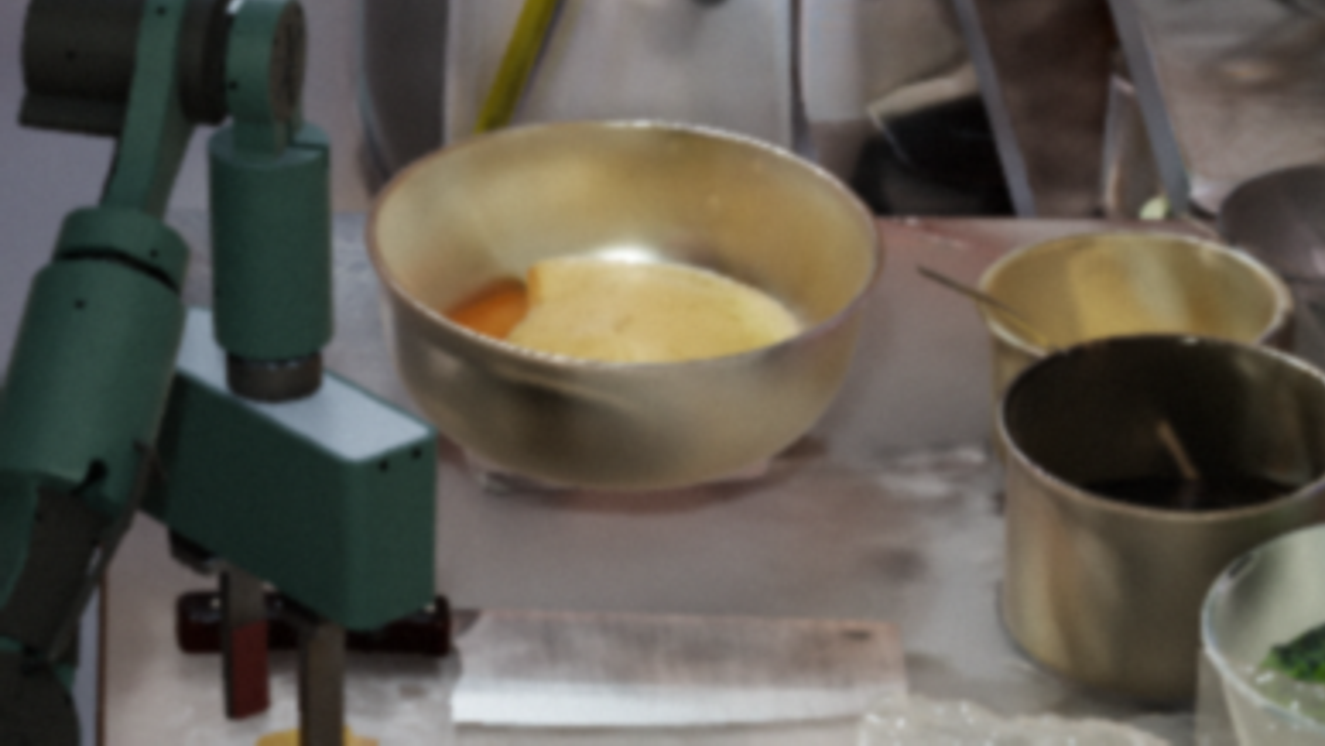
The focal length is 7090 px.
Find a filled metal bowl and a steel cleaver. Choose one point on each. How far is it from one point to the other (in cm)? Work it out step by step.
Filled metal bowl: at (645, 330), depth ≈ 303.3 cm
Steel cleaver: at (628, 672), depth ≈ 289.2 cm
Offset in the image plane ≈ 13.6 cm
Depth offset = 303.3 - 289.2 = 14.1 cm
Straight-line distance = √(offset in the image plane² + depth offset²) = √(13.6² + 14.1²) = 19.6 cm
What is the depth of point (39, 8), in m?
2.68
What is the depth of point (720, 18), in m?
4.55
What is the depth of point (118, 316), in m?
2.61
